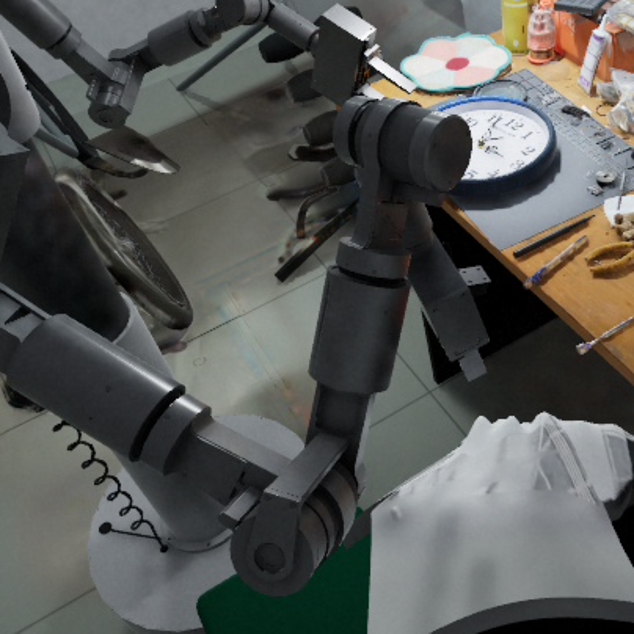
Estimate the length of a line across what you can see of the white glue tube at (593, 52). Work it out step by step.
True size ≈ 11.6 cm
Edges: (582, 90), (601, 30)
Size in pixels = √((601 - 582)² + (90 - 30)²) = 63 px
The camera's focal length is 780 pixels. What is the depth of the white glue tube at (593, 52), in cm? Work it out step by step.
Depth = focal length · true size / size in pixels = 780 · 11.6 / 63 = 143.6 cm
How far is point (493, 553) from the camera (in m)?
0.813
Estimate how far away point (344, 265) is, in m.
0.627
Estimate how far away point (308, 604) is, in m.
1.190
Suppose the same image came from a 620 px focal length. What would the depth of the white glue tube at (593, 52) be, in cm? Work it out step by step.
Depth = focal length · true size / size in pixels = 620 · 11.6 / 63 = 114.2 cm
